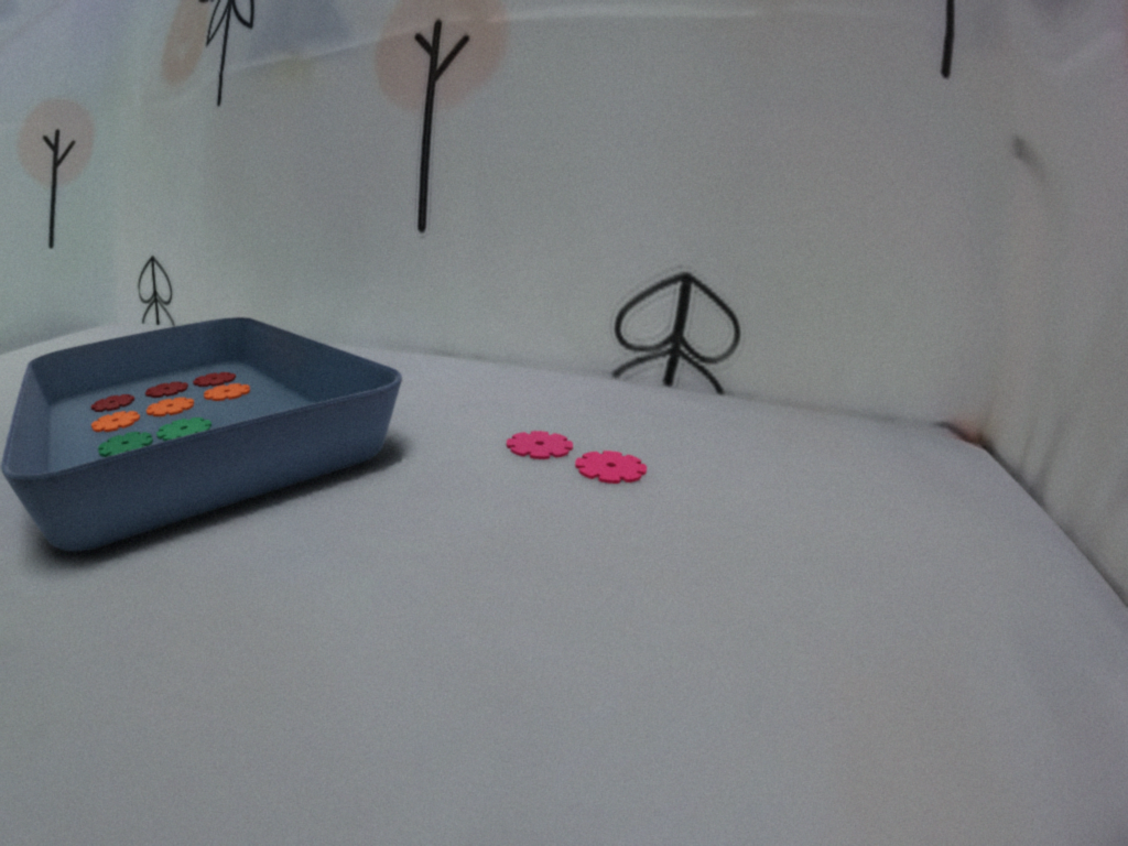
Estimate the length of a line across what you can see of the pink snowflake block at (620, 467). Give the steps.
Real size ≈ 3.3 cm
Opposite edges: (576, 467), (646, 467)
Size in pixels = 646 - 576 = 70 px
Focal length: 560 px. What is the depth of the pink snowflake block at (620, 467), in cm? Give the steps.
Depth = focal length × real size / size in pixels = 560 × 3.3 / 70 = 26.4 cm
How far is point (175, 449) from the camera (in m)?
0.166
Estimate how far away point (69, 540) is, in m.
0.144
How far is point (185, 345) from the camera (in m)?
0.370
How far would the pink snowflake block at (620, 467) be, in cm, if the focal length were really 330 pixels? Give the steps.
Depth = focal length × real size / size in pixels = 330 × 3.3 / 70 = 15.6 cm
